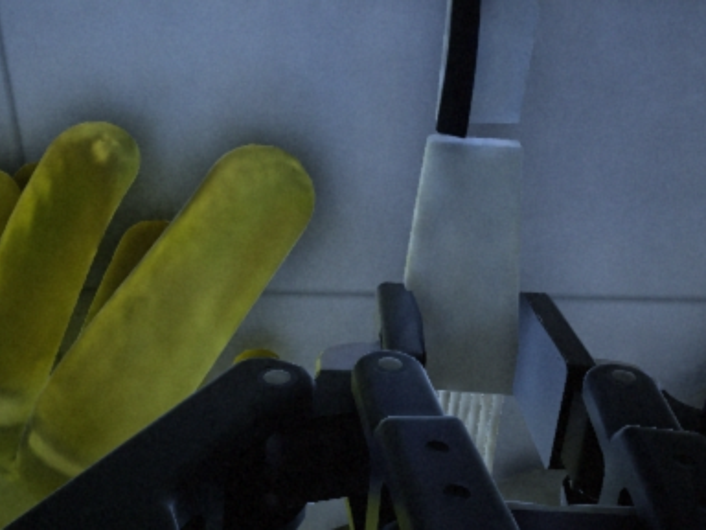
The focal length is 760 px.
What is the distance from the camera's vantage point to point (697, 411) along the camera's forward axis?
0.128 metres

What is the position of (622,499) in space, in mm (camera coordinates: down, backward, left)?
(32, -102, -36)

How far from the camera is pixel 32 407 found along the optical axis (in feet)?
0.613

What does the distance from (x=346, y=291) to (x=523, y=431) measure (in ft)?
0.235

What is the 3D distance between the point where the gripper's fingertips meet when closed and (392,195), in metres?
0.045

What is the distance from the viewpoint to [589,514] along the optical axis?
96mm

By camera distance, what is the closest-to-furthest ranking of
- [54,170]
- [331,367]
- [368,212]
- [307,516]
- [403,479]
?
[403,479] < [331,367] < [54,170] < [368,212] < [307,516]

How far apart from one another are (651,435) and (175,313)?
10.5 cm

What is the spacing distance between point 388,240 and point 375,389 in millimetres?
93

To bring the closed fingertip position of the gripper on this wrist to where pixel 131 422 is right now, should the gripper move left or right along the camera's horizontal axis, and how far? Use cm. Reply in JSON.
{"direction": "left", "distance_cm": 7.4}

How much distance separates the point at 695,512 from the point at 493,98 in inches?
3.27

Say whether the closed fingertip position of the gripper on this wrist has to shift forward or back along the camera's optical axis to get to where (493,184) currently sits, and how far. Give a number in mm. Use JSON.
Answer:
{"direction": "back", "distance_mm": 22}

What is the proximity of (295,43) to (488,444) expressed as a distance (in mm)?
105

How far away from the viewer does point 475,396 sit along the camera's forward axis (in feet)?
0.564

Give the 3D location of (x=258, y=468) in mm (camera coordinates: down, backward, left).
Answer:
(31, -117, 15)

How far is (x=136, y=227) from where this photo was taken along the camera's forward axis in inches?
7.77

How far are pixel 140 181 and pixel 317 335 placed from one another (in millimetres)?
64

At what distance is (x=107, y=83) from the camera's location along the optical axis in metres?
0.188

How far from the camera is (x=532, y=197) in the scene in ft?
0.652

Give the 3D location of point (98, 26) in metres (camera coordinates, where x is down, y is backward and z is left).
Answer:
(-0.057, -0.182, 0.060)

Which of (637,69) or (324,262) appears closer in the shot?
(637,69)

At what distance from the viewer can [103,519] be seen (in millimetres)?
84

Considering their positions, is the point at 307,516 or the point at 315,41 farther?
the point at 307,516

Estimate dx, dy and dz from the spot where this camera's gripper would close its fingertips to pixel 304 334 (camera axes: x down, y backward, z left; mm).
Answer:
(5, -46, 37)

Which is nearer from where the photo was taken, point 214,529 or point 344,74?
point 214,529

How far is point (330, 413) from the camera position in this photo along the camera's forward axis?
4.68 inches

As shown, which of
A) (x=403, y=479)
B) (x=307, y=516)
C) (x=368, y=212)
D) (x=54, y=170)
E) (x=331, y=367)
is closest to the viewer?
(x=403, y=479)
